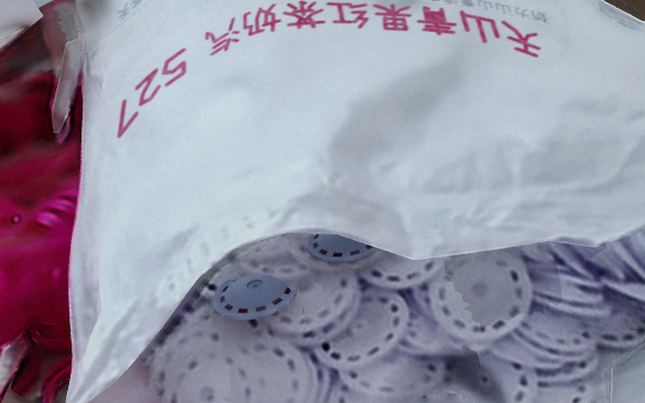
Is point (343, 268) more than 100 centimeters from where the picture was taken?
no
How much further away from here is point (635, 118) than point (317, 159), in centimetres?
10.0
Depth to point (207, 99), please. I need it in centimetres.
47.7
